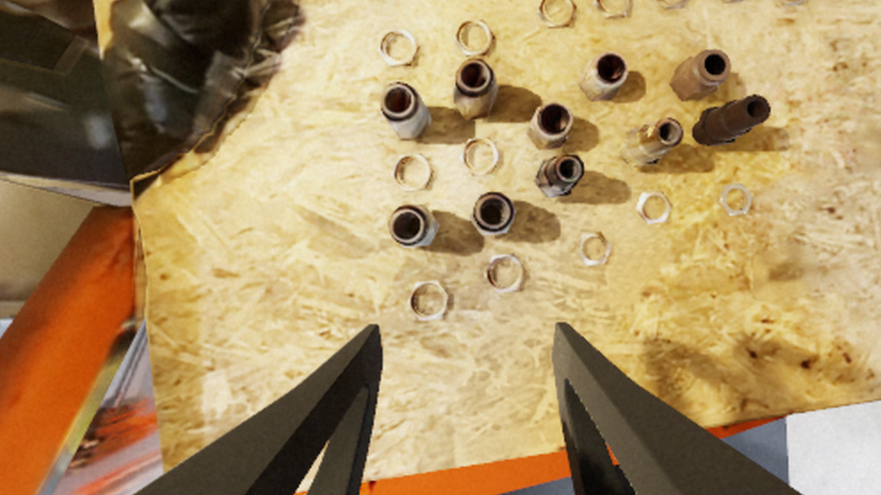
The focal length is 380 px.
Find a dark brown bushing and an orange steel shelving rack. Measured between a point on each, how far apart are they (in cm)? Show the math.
Dark brown bushing: pixel (721, 127), depth: about 24.3 cm
Orange steel shelving rack: pixel (86, 324), depth: about 21.8 cm
Gap across the image: about 39.7 cm
Depth gap = 24.3 - 21.8 = 2.5 cm
Distance = sqrt(gap across the image^2 + depth gap^2) = sqrt(39.7^2 + 2.5^2) = 39.8 cm
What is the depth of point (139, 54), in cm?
21.9
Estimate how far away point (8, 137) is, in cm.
28.7
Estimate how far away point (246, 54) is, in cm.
25.6
